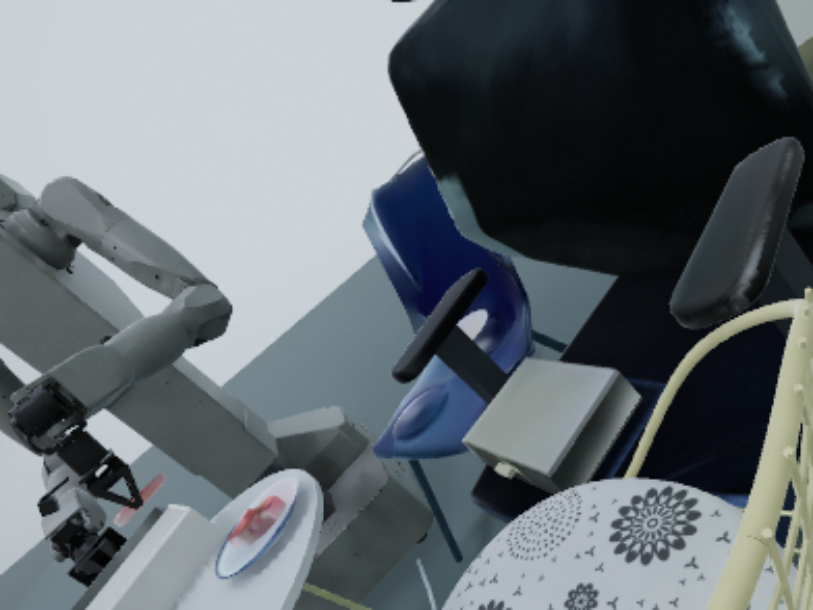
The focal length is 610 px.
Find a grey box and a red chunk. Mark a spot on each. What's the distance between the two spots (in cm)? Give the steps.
Grey box: at (525, 440), depth ≈ 86.6 cm
Red chunk: at (262, 521), depth ≈ 81.2 cm
Difference in the image plane ≈ 37.4 cm
Depth difference = 86.6 − 81.2 = 5.4 cm
Straight-line distance = √(difference in the image plane² + depth difference²) = √(37.4² + 5.4²) = 37.8 cm
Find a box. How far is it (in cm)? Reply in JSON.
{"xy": [173, 559], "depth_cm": 90.3}
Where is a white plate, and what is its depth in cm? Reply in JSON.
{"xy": [229, 565], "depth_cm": 81.9}
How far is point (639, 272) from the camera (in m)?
1.098
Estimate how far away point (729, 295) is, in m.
0.518
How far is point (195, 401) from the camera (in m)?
1.523
